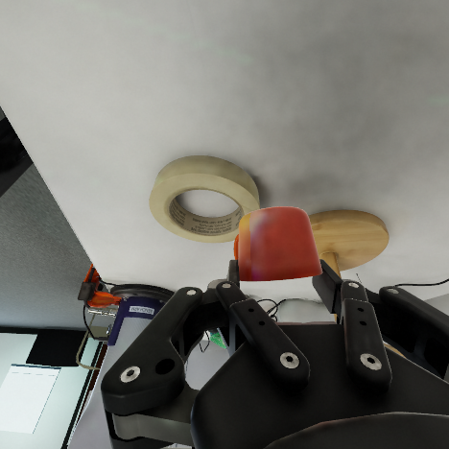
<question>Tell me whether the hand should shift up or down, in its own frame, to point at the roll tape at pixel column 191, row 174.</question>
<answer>Up.</answer>
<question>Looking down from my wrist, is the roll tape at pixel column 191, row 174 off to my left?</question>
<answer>Yes.</answer>
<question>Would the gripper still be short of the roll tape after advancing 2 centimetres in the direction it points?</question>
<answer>Yes.</answer>
